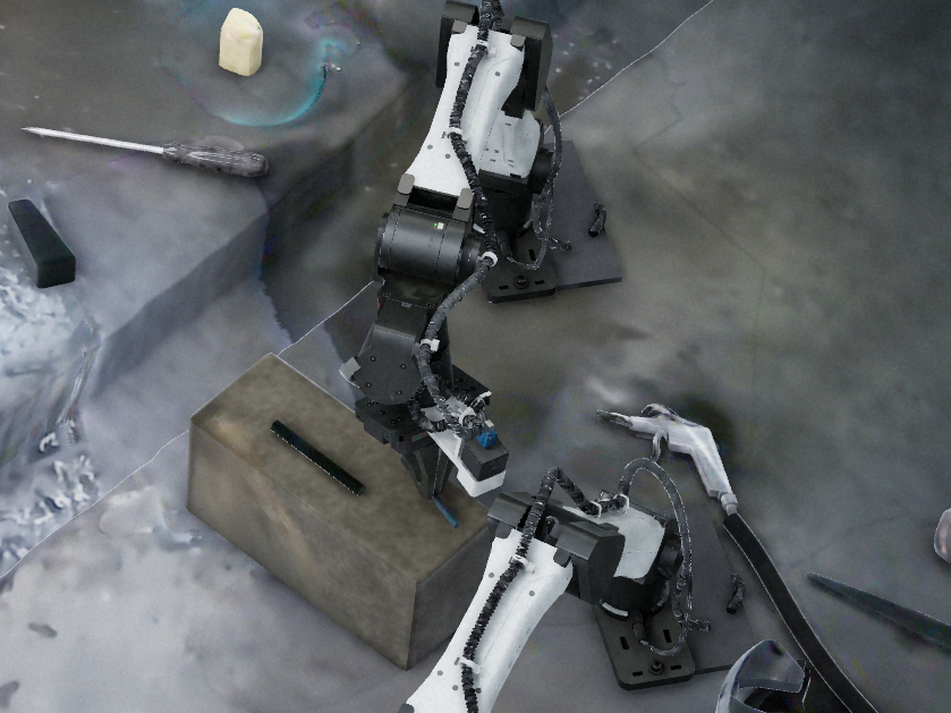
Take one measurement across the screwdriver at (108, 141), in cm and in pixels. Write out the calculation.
Actual size: about 24.4 cm
Edges: (20, 128), (268, 167)
Size in the image = sqrt((268 - 20)^2 + (167 - 128)^2) = 251 px
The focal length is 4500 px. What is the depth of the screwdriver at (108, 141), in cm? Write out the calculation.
Depth = focal length * actual size / size in the image = 4500 * 24.4 / 251 = 437.5 cm
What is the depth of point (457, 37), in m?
3.87
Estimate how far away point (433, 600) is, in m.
3.93
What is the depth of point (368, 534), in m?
3.91
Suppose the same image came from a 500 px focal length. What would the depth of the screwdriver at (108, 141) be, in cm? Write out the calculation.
Depth = focal length * actual size / size in the image = 500 * 24.4 / 251 = 48.6 cm
